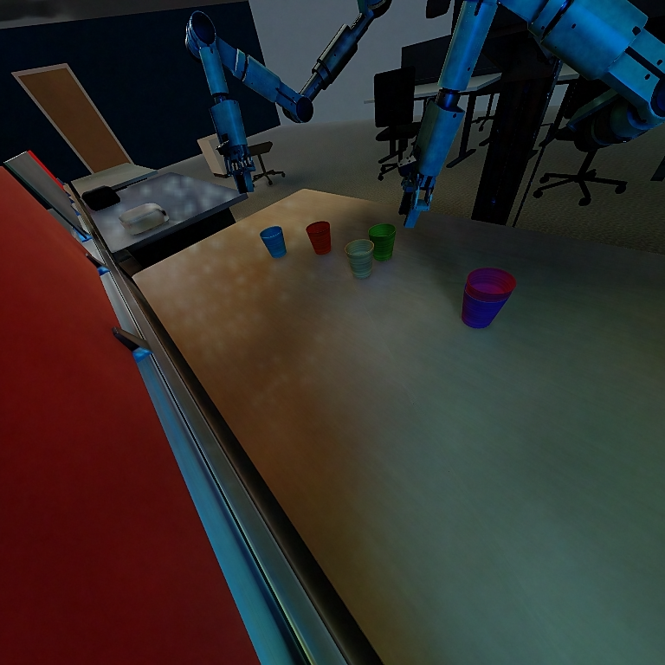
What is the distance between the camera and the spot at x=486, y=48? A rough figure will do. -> around 0.65 m
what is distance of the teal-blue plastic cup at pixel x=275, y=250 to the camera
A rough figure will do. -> around 0.81 m
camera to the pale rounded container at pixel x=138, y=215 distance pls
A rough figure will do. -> around 1.20 m
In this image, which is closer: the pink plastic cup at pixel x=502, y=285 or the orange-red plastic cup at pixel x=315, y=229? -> the pink plastic cup
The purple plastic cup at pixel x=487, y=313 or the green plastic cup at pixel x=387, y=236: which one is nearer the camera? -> the purple plastic cup
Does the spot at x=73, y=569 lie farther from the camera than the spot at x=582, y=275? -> no
